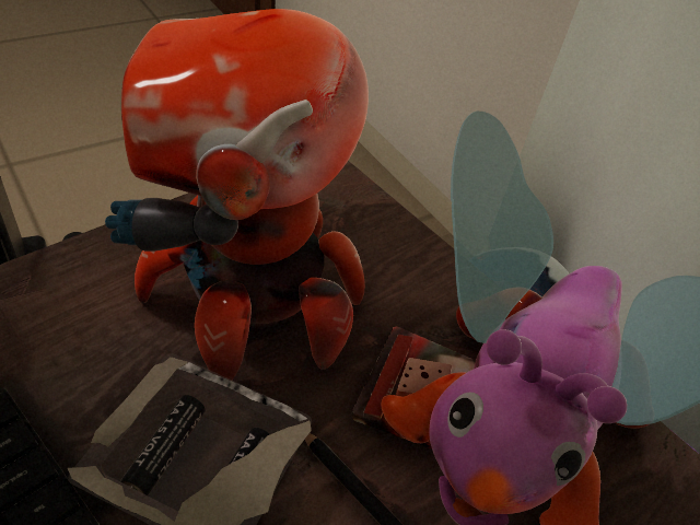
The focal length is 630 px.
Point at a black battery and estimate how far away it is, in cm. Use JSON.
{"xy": [165, 440], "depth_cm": 29.2}
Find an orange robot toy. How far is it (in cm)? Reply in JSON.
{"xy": [257, 220], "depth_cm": 29.3}
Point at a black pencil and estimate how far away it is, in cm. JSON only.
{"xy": [374, 506], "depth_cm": 29.2}
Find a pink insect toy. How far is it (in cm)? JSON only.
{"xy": [545, 386], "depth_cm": 23.9}
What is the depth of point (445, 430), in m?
0.248
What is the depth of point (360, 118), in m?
0.265
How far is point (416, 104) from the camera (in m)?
1.523
